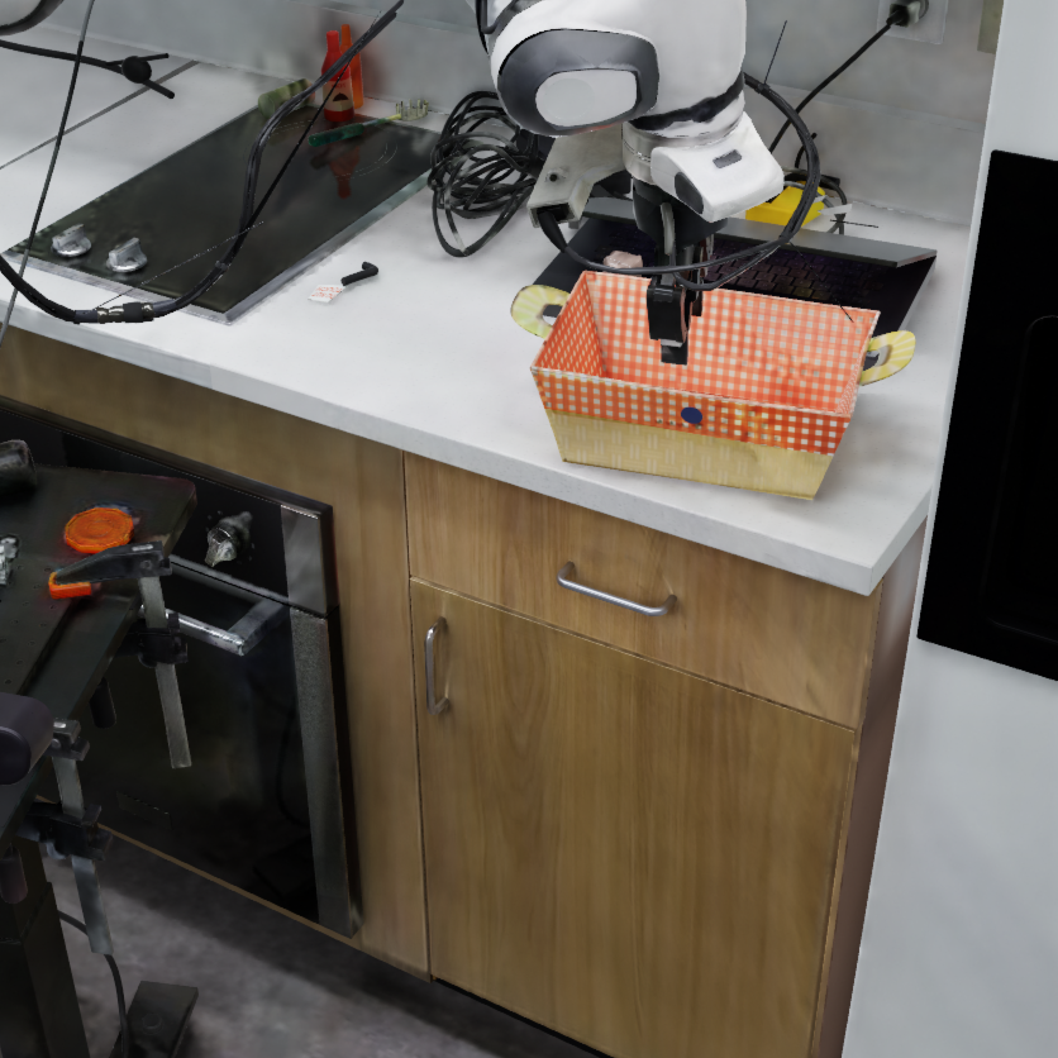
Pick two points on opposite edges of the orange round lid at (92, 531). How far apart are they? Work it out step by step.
Physical span ≈ 6.3 cm
Edge pixels: (65, 540), (131, 519)
Apparent span = √((131 − 65)² + (540 − 519)²) = 69 px
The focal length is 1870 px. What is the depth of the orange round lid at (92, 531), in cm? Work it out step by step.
Depth = focal length × physical span ÷ apparent span = 1870 × 6.3 ÷ 69 = 170.7 cm
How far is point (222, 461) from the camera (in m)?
1.878
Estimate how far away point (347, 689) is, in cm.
195.7
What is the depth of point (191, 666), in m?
2.038
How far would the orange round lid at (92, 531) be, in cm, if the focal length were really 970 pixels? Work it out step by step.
Depth = focal length × physical span ÷ apparent span = 970 × 6.3 ÷ 69 = 88.6 cm
